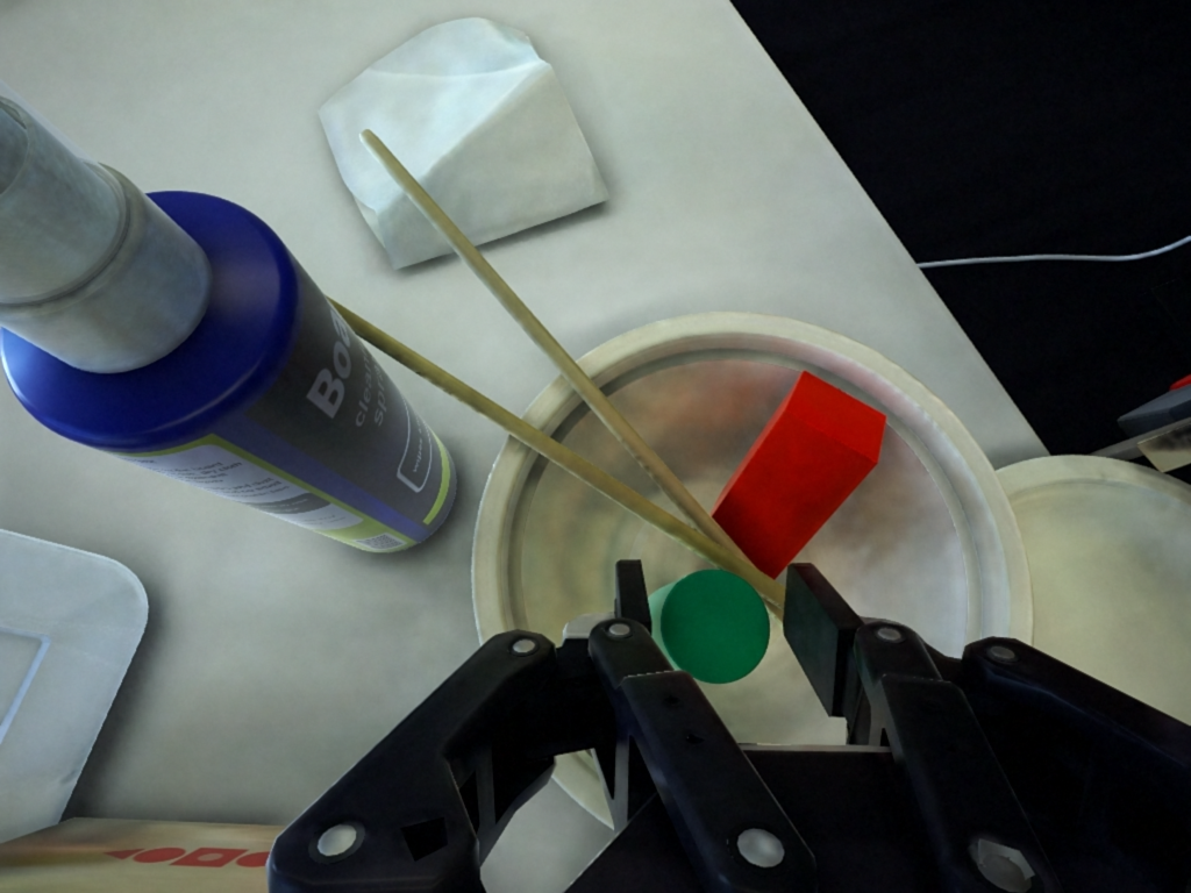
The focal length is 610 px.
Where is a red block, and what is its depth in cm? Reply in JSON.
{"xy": [789, 486], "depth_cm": 18.6}
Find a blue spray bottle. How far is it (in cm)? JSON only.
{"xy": [244, 344], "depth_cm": 10.2}
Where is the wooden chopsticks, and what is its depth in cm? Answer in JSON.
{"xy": [692, 508], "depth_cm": 19.1}
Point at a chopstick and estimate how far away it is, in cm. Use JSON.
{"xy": [446, 379], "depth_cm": 17.0}
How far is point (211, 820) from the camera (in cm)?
20.4
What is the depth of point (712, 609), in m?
0.164
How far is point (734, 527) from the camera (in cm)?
20.3
